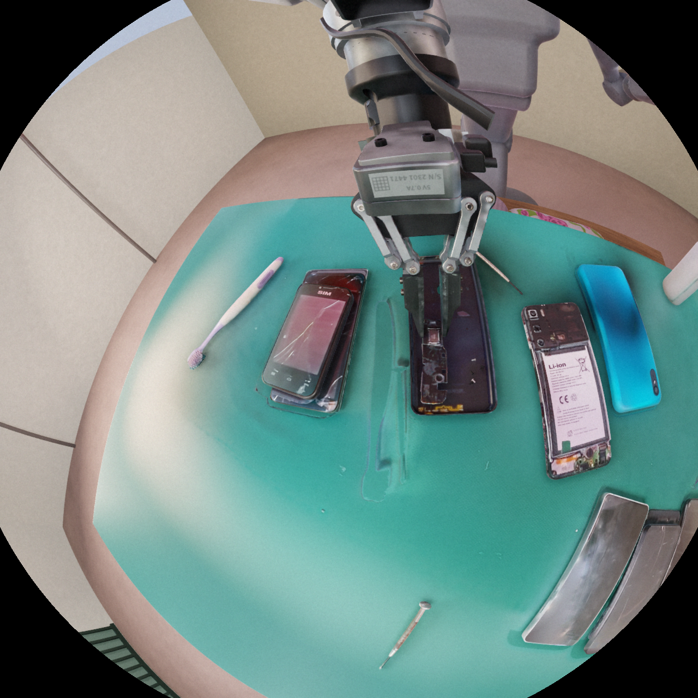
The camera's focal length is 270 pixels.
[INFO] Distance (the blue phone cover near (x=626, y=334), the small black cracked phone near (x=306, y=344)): 34.0 centimeters
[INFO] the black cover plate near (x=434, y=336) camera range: 21.8 centimeters
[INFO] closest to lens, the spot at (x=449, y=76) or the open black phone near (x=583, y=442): the spot at (x=449, y=76)
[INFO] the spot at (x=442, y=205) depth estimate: 9.0 centimeters
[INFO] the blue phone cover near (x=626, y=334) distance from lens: 17.5 centimeters
